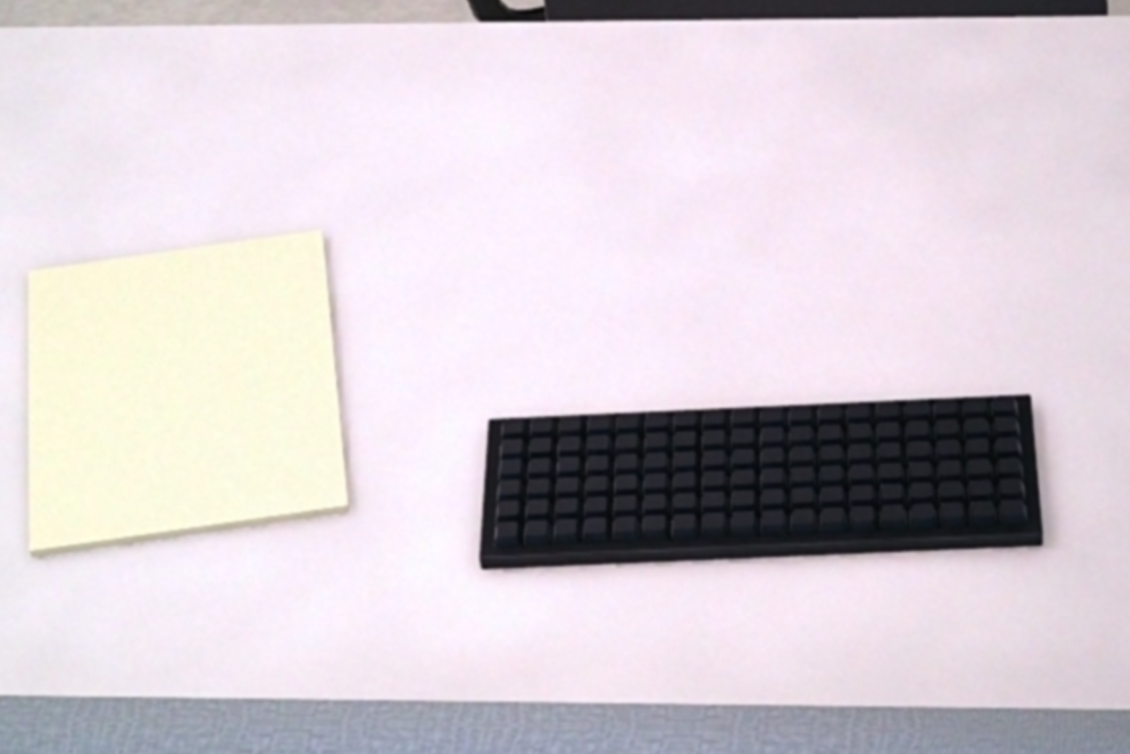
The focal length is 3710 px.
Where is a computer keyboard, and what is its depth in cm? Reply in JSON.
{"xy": [580, 483], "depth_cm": 241.1}
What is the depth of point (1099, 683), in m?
2.271
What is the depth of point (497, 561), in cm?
237.7
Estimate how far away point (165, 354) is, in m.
2.550
